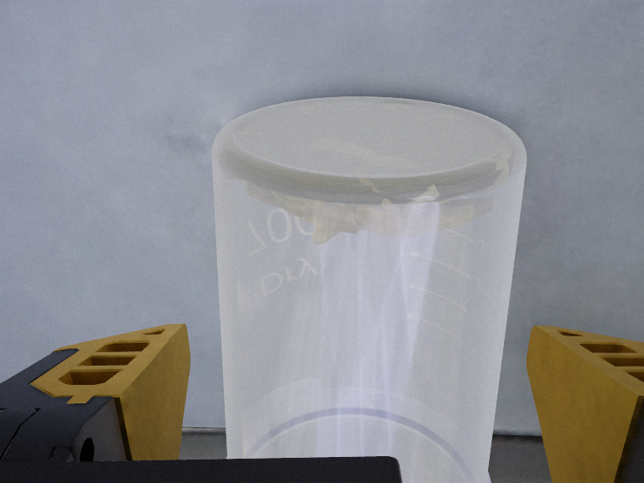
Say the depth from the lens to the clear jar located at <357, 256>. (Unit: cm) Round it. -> Roughly 14 centimetres.
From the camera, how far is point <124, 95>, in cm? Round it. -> Roughly 24 centimetres.
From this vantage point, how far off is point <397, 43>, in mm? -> Roughly 199 millimetres.
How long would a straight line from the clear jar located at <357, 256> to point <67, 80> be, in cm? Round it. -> Roughly 16 centimetres.
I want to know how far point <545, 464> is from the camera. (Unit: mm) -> Roughly 247 millimetres.
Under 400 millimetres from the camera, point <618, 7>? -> Yes.
